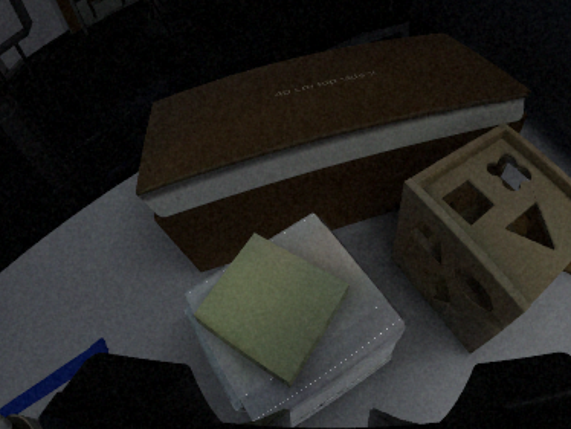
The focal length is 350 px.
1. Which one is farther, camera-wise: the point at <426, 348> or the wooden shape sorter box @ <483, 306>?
the point at <426, 348>
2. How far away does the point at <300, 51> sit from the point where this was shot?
104.3 centimetres
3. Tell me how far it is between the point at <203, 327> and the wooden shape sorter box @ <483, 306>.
22.0 centimetres
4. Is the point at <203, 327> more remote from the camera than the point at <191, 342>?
no
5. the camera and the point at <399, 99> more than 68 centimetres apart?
no
